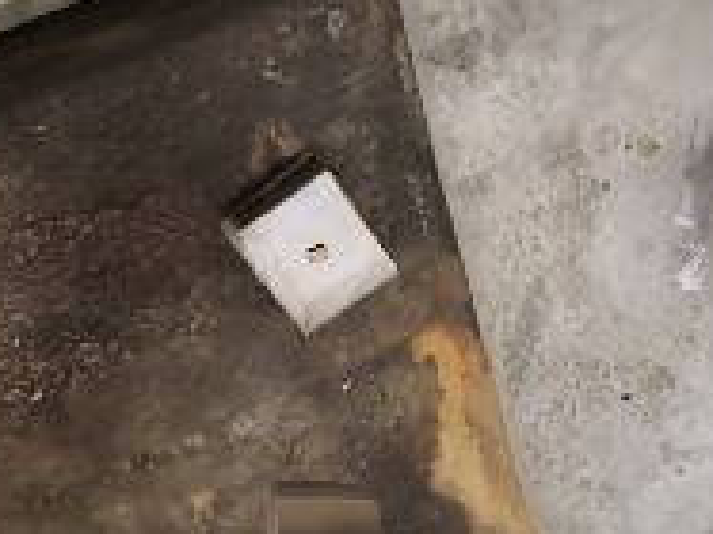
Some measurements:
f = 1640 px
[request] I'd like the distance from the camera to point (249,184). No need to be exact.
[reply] 13 in
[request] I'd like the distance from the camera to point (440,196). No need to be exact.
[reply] 13 in
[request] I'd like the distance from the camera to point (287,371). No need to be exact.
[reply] 13 in
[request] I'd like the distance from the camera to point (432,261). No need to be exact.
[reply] 14 in
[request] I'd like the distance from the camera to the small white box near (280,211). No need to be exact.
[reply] 12 in
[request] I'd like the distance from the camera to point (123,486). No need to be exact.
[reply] 13 in
